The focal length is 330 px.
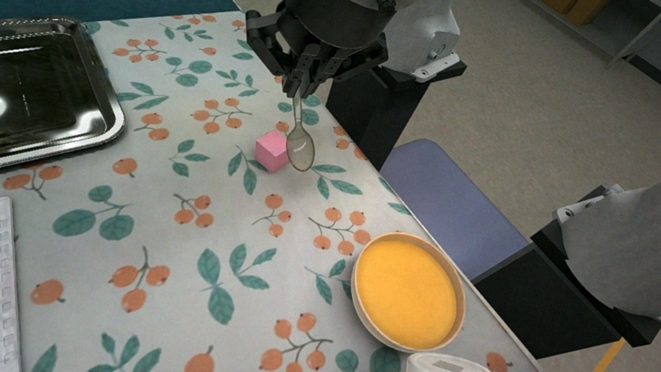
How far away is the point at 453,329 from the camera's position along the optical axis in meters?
0.322

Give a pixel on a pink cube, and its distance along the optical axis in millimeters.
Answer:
(270, 155), 414 millimeters

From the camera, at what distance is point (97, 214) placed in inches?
13.78

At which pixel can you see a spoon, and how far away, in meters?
(297, 144), 0.358 meters

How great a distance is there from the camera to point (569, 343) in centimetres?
47.6

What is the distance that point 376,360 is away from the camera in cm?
33.3

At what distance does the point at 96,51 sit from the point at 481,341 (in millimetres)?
624

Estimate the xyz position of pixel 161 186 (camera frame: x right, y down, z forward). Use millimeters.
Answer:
(-197, 1, 387)

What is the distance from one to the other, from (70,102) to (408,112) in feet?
1.983

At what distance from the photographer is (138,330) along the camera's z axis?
29.9 centimetres

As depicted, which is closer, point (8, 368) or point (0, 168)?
point (8, 368)

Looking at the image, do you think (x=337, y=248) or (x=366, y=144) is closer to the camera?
(x=337, y=248)

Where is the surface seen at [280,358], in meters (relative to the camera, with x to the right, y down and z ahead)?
(-0.047, 0.163, 0.313)

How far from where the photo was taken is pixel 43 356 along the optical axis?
27.2 cm

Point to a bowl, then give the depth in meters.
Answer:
(394, 287), 0.335 meters

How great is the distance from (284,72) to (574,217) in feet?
1.448

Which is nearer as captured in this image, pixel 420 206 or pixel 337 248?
pixel 337 248

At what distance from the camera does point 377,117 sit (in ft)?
2.247

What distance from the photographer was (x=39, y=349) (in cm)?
27.4

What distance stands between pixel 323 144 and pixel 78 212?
0.998 ft
